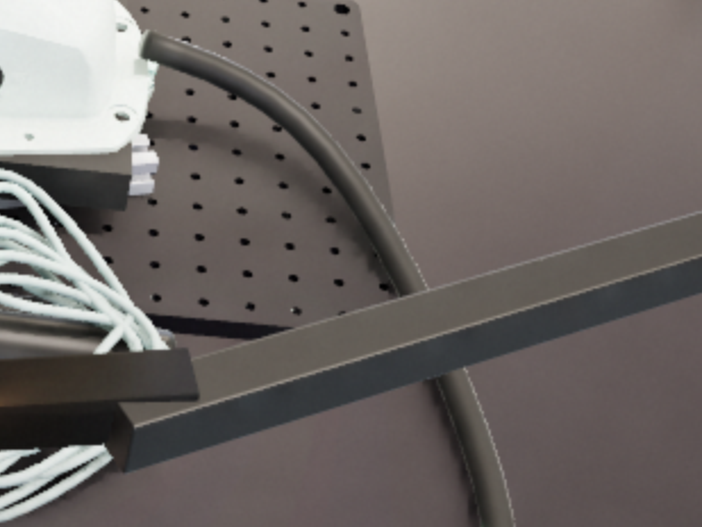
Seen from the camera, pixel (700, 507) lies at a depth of 1105 mm.
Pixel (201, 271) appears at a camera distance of 1138 mm.
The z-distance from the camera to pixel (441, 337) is 666 mm.
